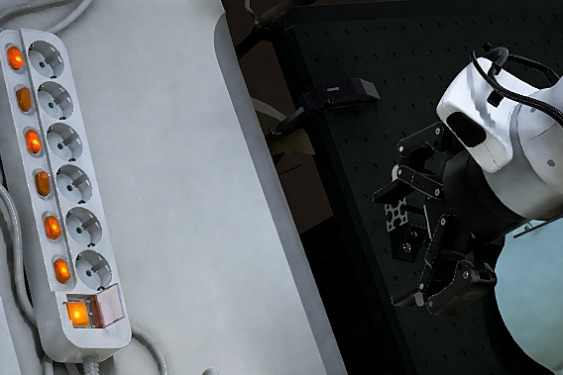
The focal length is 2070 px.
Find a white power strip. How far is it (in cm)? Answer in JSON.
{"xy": [35, 78], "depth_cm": 186.6}
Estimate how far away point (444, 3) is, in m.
2.327
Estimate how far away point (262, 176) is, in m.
2.073
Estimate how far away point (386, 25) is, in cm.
222.5
